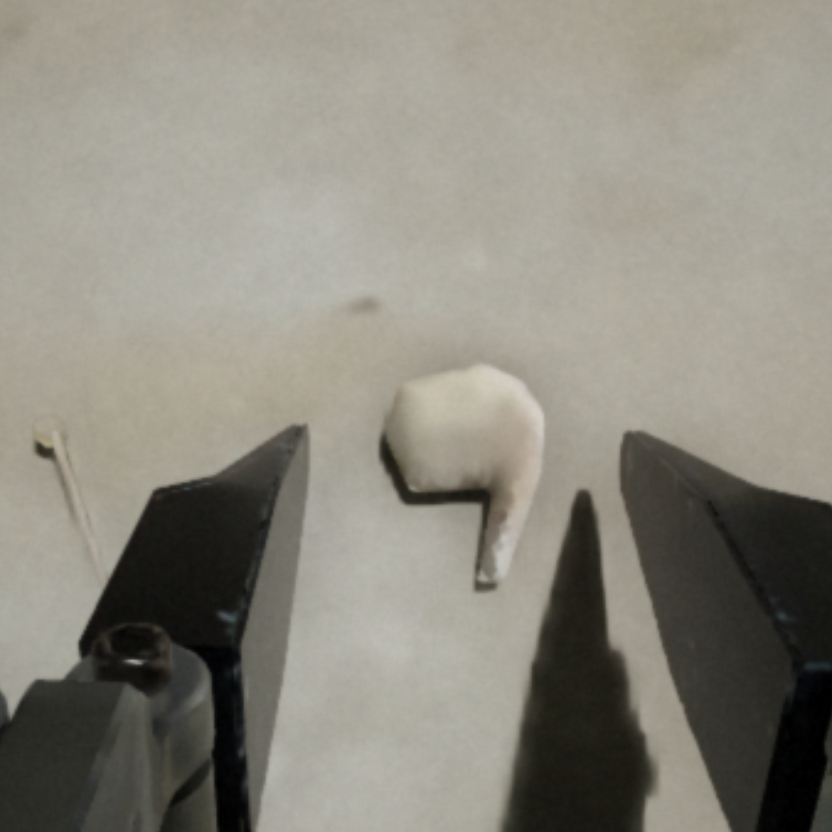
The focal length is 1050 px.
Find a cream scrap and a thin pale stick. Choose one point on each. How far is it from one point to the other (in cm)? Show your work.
Cream scrap: pixel (444, 436), depth ~ 13.8 cm
Thin pale stick: pixel (45, 429), depth ~ 14.4 cm
Gap in the image plane ~ 5.4 cm
Depth gap = 14.4 - 13.8 = 0.6 cm
Straight-line distance = sqrt(gap in the image plane**2 + depth gap**2) = sqrt(5.4**2 + 0.6**2) = 5.4 cm
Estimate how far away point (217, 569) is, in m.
0.086
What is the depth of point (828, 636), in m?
0.077
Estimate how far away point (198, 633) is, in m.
0.077
